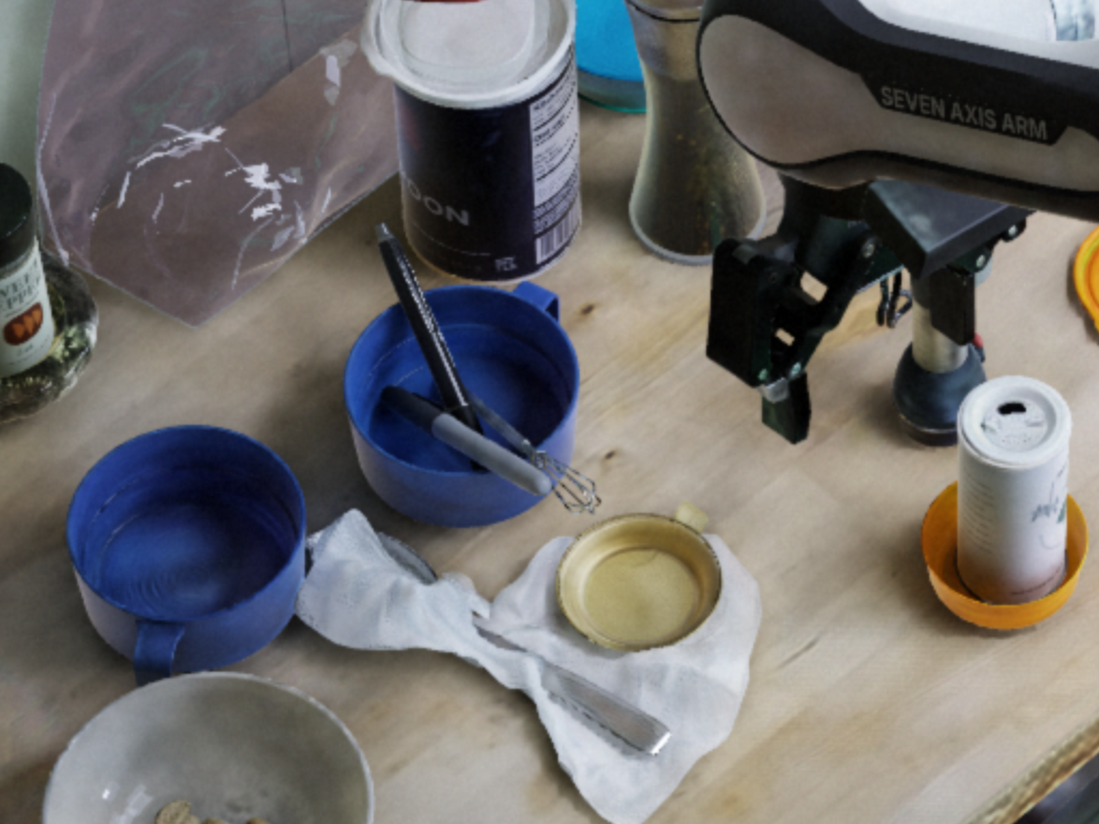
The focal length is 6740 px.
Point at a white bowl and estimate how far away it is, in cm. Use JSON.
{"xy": [185, 730], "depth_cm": 294.8}
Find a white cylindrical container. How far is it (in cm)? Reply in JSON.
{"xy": [994, 516], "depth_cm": 296.0}
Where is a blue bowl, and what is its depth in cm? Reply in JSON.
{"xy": [174, 518], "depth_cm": 304.8}
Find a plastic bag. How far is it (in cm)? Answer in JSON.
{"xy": [235, 134], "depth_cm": 309.7}
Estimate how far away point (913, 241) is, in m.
2.601
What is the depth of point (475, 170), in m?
3.064
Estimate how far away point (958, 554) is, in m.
3.015
